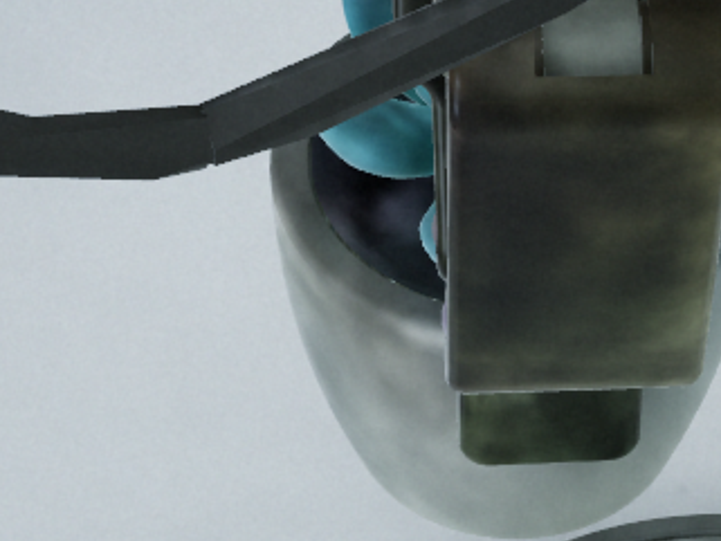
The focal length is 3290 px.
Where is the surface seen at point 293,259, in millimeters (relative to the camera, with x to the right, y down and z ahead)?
(-8, -1, 407)

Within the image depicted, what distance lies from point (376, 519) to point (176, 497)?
3.2 centimetres

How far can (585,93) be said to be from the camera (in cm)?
30.3

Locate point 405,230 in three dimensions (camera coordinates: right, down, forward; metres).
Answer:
(0.006, -0.005, 0.406)

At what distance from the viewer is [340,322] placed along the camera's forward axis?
0.403 m

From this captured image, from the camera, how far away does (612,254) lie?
0.325 m

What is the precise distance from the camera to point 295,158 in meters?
0.412

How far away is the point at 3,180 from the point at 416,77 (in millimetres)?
329

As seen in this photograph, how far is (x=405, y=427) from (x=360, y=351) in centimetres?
1.4

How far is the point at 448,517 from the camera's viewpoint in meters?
0.432

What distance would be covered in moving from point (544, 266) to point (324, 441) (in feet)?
0.672

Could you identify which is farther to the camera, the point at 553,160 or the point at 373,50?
the point at 553,160

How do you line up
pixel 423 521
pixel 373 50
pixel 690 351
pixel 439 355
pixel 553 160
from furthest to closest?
pixel 423 521
pixel 439 355
pixel 690 351
pixel 553 160
pixel 373 50

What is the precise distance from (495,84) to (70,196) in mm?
270

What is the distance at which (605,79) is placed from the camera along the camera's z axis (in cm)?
30.3

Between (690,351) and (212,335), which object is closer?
(690,351)

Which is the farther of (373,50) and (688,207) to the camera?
(688,207)

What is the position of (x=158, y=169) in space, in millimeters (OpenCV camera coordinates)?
(-15, -7, 242)

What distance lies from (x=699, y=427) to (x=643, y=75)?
22.9cm

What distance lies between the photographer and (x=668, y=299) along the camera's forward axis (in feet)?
1.090

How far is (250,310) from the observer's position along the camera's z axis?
547 mm

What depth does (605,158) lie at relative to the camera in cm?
31.0

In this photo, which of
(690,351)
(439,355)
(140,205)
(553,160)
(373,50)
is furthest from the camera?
(140,205)
